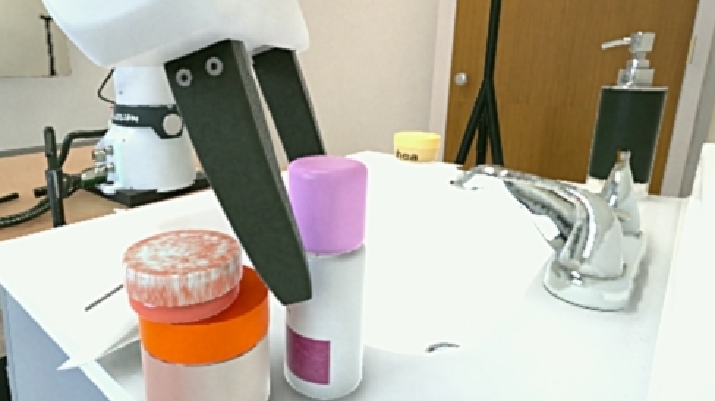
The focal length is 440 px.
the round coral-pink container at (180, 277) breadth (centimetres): 5
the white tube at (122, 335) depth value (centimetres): 23
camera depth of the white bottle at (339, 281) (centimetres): 20
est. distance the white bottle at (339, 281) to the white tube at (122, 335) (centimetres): 12
